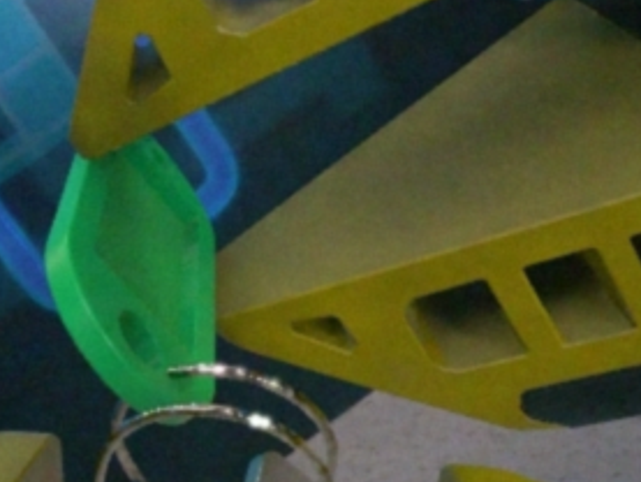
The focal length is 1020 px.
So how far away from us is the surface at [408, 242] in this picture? 0.103 meters.
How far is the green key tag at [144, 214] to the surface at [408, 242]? 0.030 meters.
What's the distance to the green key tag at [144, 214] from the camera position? 0.112 meters.
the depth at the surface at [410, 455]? 0.524 meters.
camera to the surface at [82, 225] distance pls 0.090 meters.
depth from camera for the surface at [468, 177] 0.108 meters.
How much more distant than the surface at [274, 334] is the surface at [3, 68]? 0.397 meters.
